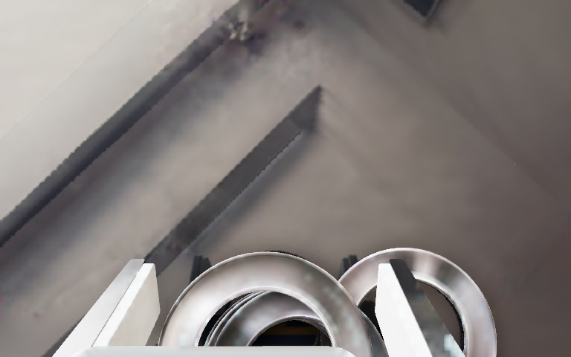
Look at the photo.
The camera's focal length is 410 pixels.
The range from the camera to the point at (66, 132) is 6.8 inches.
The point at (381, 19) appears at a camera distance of 7.1 inches.
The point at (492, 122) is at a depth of 6.8 inches.
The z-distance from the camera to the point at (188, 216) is 6.6 inches.
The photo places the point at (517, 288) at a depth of 6.3 inches.
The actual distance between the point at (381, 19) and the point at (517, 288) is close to 4.9 inches.
